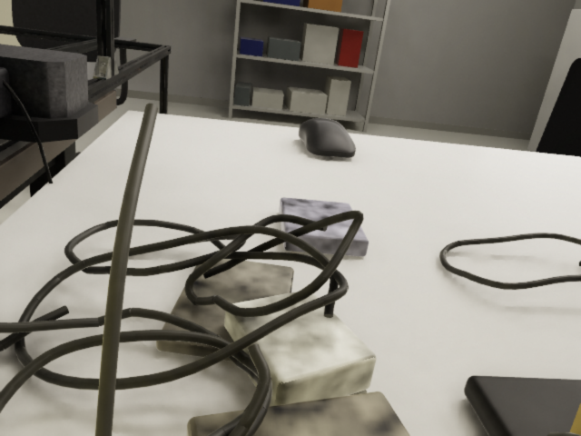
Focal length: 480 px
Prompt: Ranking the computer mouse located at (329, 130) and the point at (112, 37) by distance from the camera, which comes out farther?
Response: It would be the point at (112, 37).

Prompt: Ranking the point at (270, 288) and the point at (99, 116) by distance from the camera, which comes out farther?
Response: It would be the point at (99, 116).

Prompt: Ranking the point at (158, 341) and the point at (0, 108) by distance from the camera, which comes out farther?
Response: It would be the point at (0, 108).

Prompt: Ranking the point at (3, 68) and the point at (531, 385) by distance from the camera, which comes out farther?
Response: It would be the point at (3, 68).

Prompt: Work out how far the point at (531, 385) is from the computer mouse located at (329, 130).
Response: About 16.7 inches.

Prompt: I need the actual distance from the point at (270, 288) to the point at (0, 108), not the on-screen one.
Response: Roughly 10.3 inches in a straight line.

